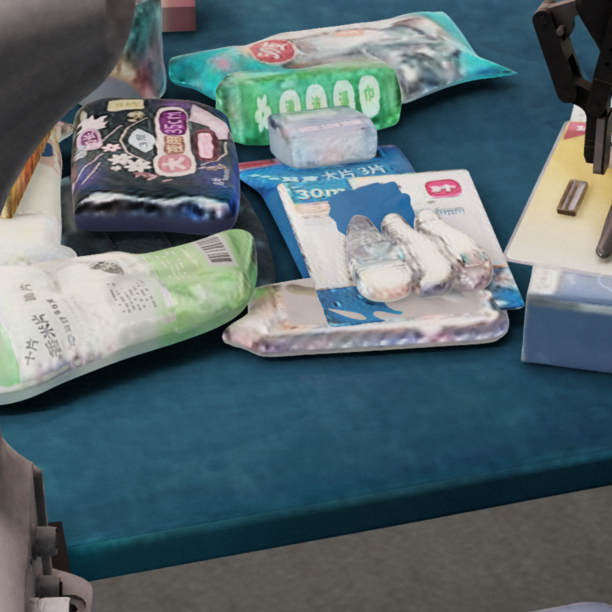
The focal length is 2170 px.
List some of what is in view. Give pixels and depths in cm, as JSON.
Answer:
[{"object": "small pale box", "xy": [351, 142], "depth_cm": 146.8}, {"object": "black sanitary pad package", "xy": [190, 141], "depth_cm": 143.7}, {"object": "flat package", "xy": [297, 306], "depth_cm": 131.3}]

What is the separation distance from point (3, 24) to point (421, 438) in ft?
1.499

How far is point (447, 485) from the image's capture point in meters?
1.200

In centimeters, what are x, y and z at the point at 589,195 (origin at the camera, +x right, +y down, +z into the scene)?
(17.7, -6.9, 135.9)

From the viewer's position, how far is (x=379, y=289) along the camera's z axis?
1309mm

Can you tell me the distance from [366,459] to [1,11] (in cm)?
44.0

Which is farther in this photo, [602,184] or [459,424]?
[602,184]

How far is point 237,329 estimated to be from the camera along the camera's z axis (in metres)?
1.296

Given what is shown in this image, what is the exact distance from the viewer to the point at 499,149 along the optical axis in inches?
59.65

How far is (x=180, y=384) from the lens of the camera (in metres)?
1.274

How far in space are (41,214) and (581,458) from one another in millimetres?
385

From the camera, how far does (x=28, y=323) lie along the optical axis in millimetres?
1252

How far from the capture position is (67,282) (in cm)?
128.8

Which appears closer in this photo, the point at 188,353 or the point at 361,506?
the point at 361,506

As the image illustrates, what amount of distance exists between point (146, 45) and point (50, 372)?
0.376m

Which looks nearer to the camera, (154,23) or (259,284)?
(259,284)

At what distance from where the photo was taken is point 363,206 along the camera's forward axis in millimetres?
1414

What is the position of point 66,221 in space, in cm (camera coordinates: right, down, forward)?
(-15.6, -5.5, 141.0)
